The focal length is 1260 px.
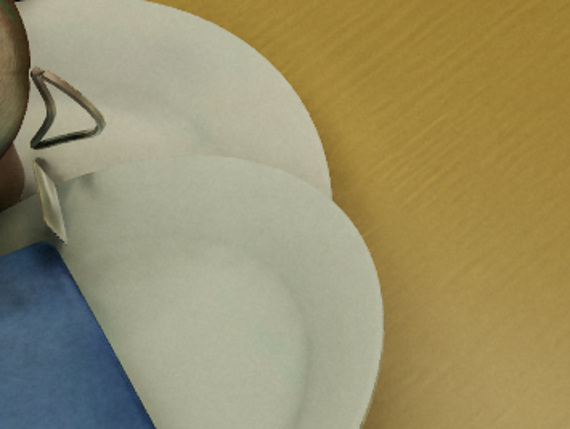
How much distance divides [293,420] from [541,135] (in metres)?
0.135

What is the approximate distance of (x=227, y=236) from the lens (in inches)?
15.13

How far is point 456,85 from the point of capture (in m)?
0.422

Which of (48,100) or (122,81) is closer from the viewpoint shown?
(48,100)

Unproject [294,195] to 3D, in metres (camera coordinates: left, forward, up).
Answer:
(-0.003, 0.372, 0.006)

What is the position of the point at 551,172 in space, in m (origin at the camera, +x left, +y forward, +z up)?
(-0.083, 0.395, 0.013)

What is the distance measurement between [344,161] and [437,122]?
0.109 feet

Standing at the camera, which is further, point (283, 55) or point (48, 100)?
point (283, 55)

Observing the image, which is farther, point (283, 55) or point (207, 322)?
point (283, 55)

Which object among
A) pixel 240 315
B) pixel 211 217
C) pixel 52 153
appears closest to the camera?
pixel 240 315

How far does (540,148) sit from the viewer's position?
40.1 cm

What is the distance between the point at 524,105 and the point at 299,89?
7.7 cm

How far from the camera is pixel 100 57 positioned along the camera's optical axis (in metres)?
0.448

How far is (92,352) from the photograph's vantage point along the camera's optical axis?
0.348 metres

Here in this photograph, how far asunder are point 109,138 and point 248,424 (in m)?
0.139

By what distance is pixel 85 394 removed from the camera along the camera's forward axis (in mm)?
336

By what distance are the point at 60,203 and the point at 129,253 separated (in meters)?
0.030

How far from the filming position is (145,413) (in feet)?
1.083

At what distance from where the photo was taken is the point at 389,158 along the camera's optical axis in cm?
41.0

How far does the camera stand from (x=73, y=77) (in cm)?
45.2

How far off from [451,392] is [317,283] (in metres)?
0.050

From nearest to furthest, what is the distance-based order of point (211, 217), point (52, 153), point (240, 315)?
point (240, 315)
point (211, 217)
point (52, 153)

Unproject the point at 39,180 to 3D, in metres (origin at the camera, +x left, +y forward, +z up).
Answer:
(0.072, 0.367, 0.010)
